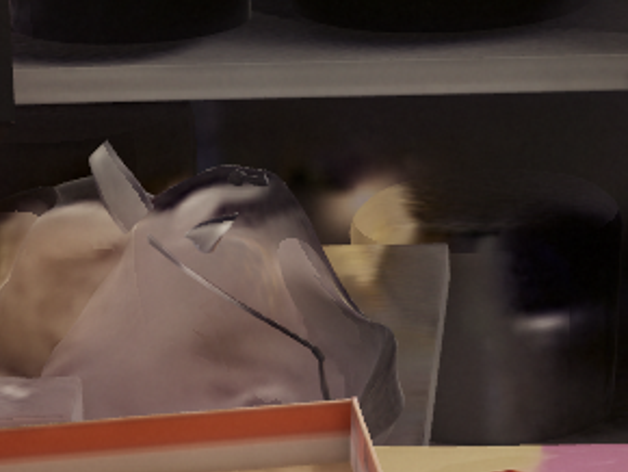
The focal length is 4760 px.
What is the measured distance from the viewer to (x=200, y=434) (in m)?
2.419

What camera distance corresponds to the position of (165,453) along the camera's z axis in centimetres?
241.9

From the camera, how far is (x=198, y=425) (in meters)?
2.418

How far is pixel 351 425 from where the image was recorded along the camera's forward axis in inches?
95.22

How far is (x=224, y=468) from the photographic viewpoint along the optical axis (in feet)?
7.950
